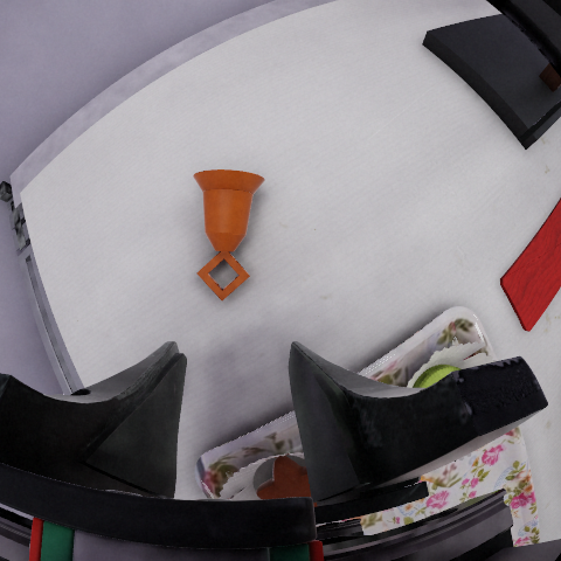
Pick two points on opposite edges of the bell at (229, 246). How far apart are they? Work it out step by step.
True size ≈ 7.6 cm
Edges: (229, 169), (229, 294)
Size in pixels = 294 - 169 = 125 px
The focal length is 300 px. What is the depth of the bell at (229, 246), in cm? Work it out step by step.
Distance from the camera = focal length * true size / size in pixels = 300 * 7.6 / 125 = 18.2 cm
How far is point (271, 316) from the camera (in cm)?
18.9
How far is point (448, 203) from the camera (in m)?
0.178
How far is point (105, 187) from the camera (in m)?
0.224
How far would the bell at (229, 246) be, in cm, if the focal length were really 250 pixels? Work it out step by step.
Distance from the camera = focal length * true size / size in pixels = 250 * 7.6 / 125 = 15.2 cm
